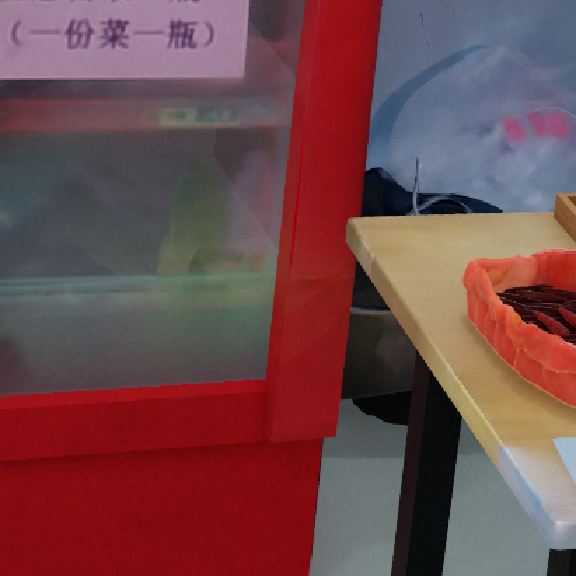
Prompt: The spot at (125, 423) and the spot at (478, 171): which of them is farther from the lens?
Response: The more distant is the spot at (478, 171).

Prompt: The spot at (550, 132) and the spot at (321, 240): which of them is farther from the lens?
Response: The more distant is the spot at (550, 132).

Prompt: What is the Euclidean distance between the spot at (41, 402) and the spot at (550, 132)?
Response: That's roughly 0.95 metres.

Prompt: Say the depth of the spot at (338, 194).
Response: Approximately 2.85 metres.

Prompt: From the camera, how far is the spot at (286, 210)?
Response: I'd estimate 2.87 metres.

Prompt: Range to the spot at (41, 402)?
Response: 2.90 metres from the camera.

